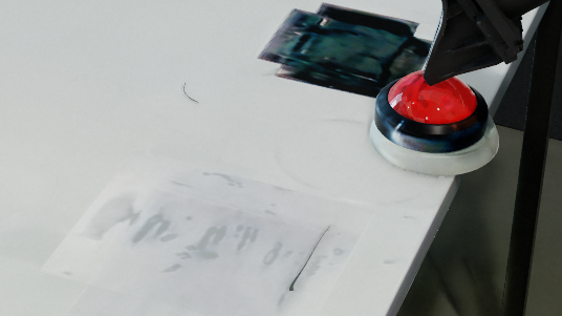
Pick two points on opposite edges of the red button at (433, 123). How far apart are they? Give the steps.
Real span ≈ 11.4 cm
Edges: (374, 114), (497, 134)
Span in the image = √((497 - 374)² + (134 - 114)²) = 125 px
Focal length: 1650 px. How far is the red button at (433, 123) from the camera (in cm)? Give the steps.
Distance from the camera = focal length · real span / span in the image = 1650 · 11.4 / 125 = 150.5 cm
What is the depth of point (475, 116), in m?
1.466
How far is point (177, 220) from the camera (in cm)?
137.3
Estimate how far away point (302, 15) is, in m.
1.677
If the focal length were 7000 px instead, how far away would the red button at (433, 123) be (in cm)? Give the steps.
Distance from the camera = focal length · real span / span in the image = 7000 · 11.4 / 125 = 638.4 cm
